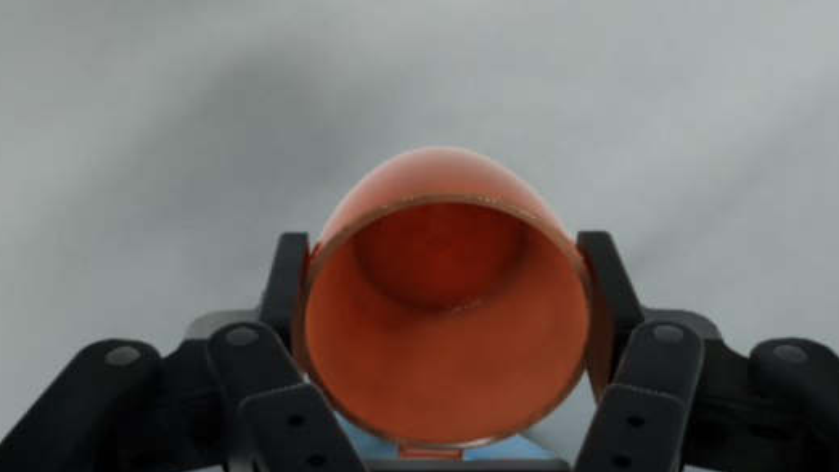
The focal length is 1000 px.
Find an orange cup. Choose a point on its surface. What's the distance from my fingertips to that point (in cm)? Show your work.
Where the fingertips would meet: at (442, 266), depth ≈ 21.3 cm
Orange cup: at (404, 325), depth ≈ 23.3 cm
Forward = object depth - fingertip depth = 23.3 - 21.3 = 2.0 cm
Right of the fingertips ≈ -0.8 cm
Down from the fingertips ≈ 1.5 cm
Straight-line distance = √(forward² + right² + down²) = √(2.0² + (-0.8)² + 1.5²) = 2.6 cm
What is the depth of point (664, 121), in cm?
32.0
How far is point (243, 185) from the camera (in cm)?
33.0
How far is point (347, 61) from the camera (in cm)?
31.2
